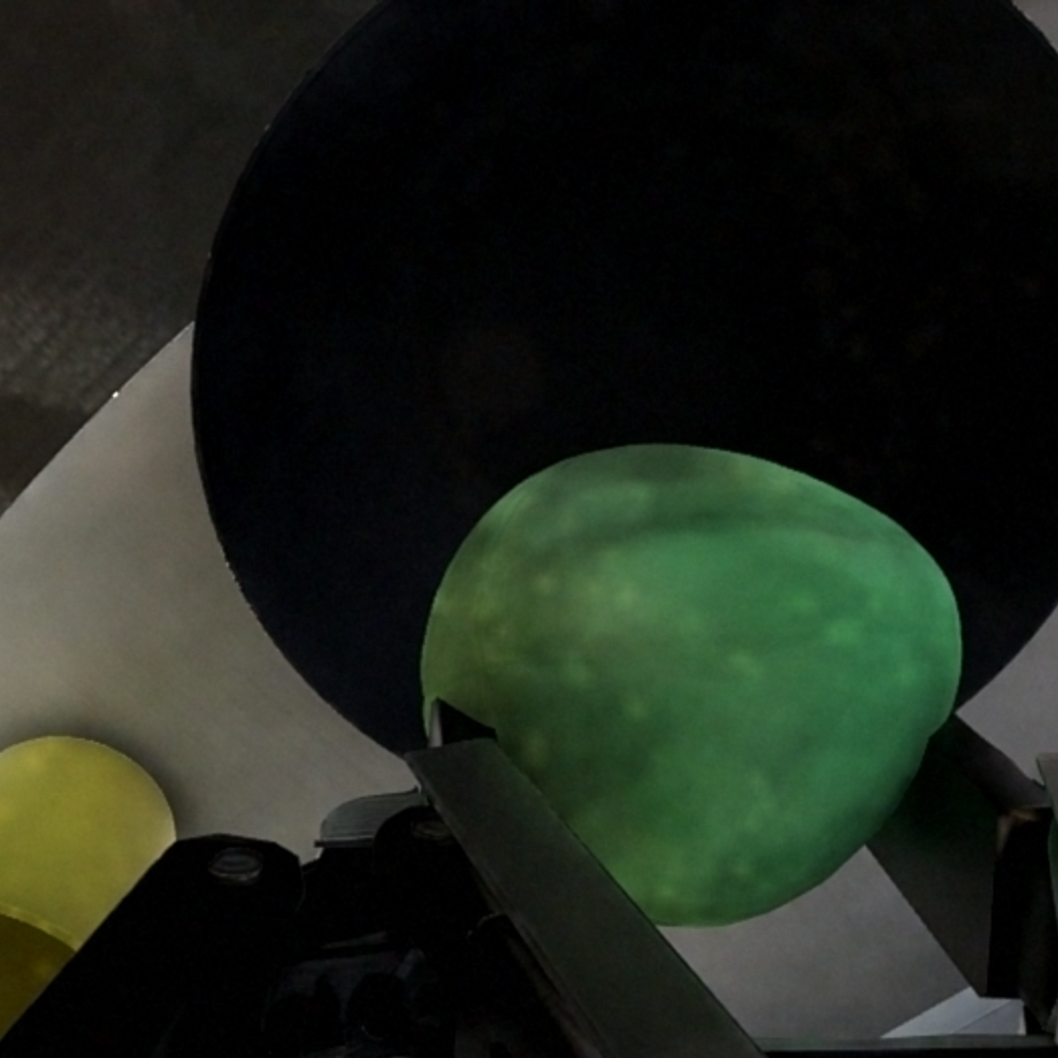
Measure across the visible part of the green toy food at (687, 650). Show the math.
Actual span ≈ 5.8 cm
Edges: (503, 497), (888, 817)
Span in pixels = √((888 - 503)² + (817 - 497)²) = 501 px
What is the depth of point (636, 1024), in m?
0.081
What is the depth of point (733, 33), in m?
0.249
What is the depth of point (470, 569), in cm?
15.4
